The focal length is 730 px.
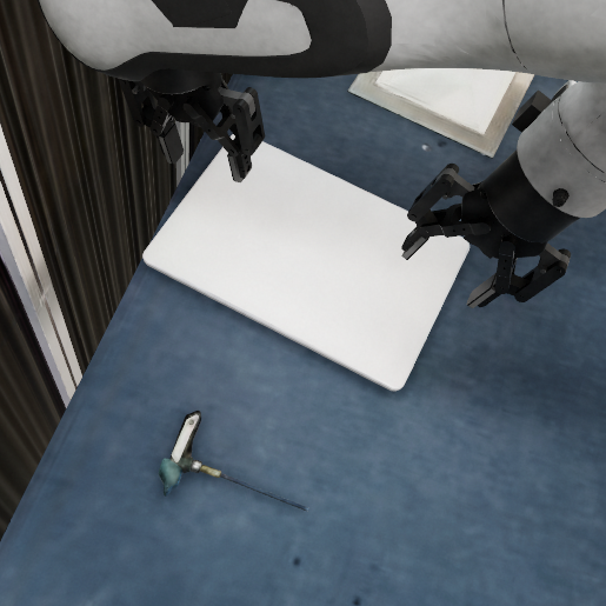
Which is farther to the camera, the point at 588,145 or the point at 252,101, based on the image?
the point at 252,101

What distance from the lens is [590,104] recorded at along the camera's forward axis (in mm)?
519

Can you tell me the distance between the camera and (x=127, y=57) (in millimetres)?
440

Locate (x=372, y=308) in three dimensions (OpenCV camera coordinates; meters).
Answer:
(0.070, 0.006, 0.748)

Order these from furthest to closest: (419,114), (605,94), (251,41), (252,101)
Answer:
(419,114) > (252,101) > (605,94) > (251,41)

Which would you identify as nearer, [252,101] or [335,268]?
[252,101]

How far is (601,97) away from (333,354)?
330 millimetres

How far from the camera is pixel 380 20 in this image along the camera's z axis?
13.10 inches

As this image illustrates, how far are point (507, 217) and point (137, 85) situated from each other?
1.183ft

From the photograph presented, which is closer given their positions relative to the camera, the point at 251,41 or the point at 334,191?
the point at 251,41

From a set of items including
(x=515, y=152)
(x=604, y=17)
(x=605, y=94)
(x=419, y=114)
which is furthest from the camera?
(x=419, y=114)

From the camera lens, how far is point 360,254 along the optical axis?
2.556 ft

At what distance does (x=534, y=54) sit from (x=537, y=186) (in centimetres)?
25.4

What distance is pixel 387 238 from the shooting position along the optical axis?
794 mm

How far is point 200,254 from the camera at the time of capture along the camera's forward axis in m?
0.75

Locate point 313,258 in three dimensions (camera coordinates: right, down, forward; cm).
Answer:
(1.1, -4.7, 76.8)

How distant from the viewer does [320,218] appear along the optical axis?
795 mm

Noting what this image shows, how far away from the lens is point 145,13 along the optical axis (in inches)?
15.84

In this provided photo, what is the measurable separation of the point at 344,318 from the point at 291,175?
18.4 cm

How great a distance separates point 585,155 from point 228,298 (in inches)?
13.98

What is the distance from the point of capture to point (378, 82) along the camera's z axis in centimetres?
92.1

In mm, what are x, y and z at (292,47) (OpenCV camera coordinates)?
(-5, -124, 361)
